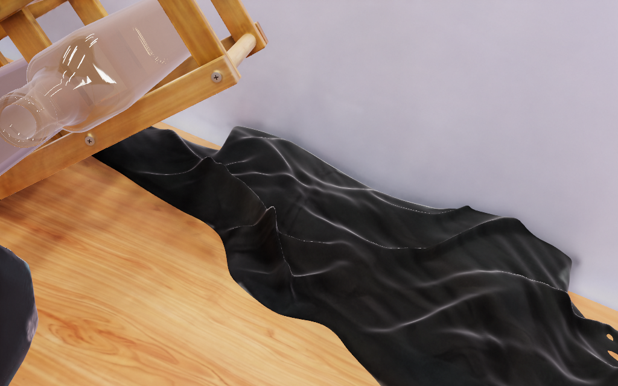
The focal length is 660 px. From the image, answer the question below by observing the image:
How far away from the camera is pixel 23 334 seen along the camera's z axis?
0.095 m

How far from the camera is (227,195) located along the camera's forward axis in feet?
1.967

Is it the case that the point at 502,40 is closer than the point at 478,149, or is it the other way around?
the point at 502,40

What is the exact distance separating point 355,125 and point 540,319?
27.2 centimetres

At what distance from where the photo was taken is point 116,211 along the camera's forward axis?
55.3 centimetres

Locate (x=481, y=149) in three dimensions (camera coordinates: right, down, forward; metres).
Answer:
(0.176, -0.045, 0.672)

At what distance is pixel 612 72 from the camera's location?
2.007 feet

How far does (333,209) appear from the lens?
0.623 metres

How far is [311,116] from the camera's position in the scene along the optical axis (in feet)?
2.345

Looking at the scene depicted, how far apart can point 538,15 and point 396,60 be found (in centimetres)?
13.9

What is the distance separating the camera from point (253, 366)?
1.434 feet

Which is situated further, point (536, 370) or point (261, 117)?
point (261, 117)

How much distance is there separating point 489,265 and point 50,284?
378 mm

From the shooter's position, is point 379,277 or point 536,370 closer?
point 536,370

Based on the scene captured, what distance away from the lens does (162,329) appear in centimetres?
44.3

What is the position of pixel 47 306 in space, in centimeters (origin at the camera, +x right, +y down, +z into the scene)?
(-17.1, 7.4, 43.0)

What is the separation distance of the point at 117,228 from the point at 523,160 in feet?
1.307
